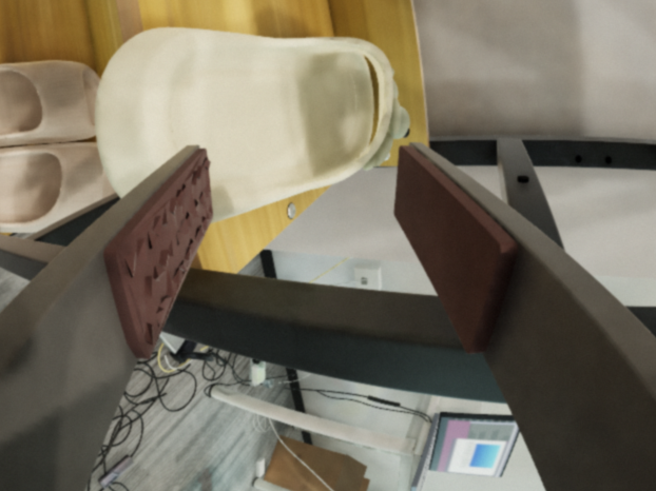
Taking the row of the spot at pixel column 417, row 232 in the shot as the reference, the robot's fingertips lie above it.
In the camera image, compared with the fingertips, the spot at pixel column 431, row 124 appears higher.
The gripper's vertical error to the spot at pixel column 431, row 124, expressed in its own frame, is 3.1 centimeters down.
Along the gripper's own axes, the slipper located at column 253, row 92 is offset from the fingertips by 2.3 centimeters left, 1.4 centimeters up and 9.3 centimeters forward.
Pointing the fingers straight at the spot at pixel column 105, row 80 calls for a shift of 6.9 centimeters left and 2.7 centimeters up.
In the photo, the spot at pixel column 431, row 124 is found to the right of the gripper.
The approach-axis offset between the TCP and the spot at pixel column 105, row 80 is 3.3 centimeters.
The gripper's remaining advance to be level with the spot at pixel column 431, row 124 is 28.8 centimeters.
